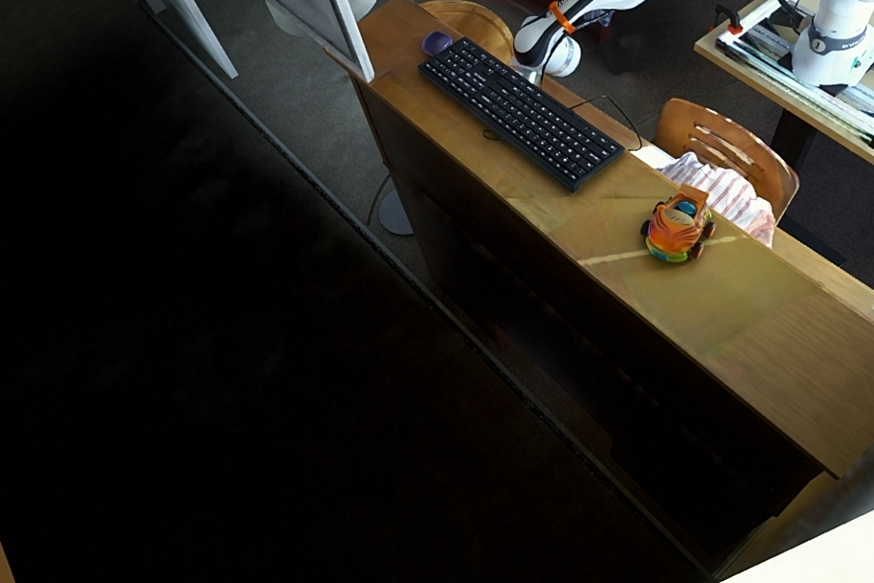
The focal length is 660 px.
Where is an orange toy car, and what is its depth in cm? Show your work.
Position in the image: (682, 211)
Edge pixels: (660, 257), (701, 189)
Span in pixels = sqrt((701 - 660)^2 + (257 - 189)^2) = 79 px
Actual span ≈ 12.5 cm
Distance = focal length * actual span / span in pixels = 660 * 12.5 / 79 = 104.4 cm
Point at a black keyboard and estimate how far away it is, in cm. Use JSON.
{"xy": [476, 73], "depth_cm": 132.8}
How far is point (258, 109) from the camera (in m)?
3.092
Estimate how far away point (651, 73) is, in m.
2.779
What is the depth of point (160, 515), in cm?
217.3
